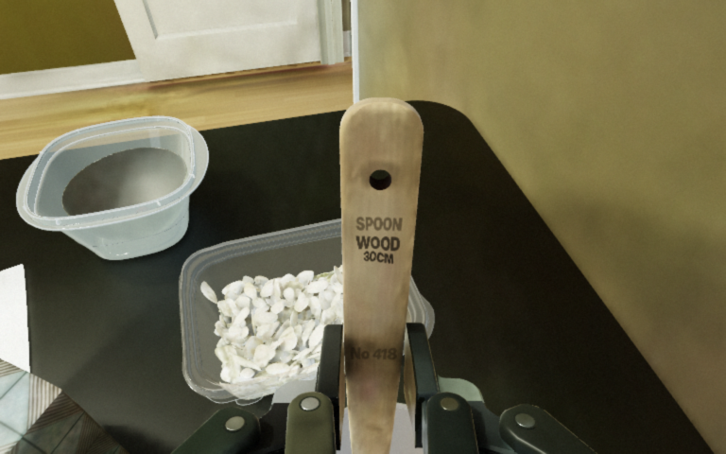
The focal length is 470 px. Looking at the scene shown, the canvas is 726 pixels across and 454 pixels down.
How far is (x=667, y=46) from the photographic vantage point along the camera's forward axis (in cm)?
33.5

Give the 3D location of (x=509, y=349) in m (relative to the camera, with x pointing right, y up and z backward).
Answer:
(0.130, -0.109, -0.413)

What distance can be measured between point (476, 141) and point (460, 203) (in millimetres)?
128

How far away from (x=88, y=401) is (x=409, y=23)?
0.782 meters

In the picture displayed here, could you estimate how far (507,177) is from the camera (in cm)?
57.6

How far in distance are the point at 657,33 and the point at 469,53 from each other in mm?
331

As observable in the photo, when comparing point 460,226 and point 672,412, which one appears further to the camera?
point 460,226

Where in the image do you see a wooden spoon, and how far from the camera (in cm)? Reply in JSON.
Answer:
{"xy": [369, 338], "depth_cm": 16.0}

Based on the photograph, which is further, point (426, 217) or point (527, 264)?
point (426, 217)

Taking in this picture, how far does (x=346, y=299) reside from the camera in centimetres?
15.0

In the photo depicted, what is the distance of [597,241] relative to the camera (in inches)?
17.70

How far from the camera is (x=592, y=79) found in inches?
16.44

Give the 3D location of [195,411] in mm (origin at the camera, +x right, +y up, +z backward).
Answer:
(-136, -150, -377)

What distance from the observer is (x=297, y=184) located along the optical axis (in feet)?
1.870

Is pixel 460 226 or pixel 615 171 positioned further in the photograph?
pixel 460 226

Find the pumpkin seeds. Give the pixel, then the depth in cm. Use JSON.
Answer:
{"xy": [302, 323], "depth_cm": 41.2}

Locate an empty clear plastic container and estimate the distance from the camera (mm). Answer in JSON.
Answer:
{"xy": [99, 141], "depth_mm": 515}

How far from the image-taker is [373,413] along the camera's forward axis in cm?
18.4

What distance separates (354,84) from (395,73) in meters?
0.433

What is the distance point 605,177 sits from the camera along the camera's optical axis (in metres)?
0.423
